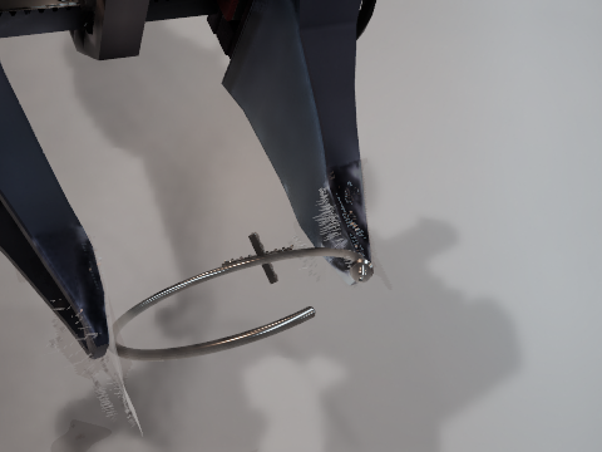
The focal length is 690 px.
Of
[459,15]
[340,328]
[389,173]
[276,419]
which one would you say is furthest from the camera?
[459,15]

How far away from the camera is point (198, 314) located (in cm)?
27.4

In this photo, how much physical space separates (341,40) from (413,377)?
0.14 m

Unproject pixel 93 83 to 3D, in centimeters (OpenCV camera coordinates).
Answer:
(-10.9, -7.5, 36.5)

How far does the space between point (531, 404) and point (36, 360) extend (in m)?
0.18

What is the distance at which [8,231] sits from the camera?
14.3 cm

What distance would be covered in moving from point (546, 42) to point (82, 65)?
0.26 meters

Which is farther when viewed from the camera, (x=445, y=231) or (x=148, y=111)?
(x=148, y=111)

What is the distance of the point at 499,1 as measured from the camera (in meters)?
0.41

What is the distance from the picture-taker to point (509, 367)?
0.26m

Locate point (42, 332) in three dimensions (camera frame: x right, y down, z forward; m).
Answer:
(-0.101, 0.041, 0.270)

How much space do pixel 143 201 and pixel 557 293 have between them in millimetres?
183

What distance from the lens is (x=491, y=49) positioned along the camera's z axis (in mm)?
379

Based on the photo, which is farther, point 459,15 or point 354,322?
point 459,15

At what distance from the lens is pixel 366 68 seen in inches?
14.57

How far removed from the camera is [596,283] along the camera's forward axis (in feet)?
0.92

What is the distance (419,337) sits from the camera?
0.27 meters
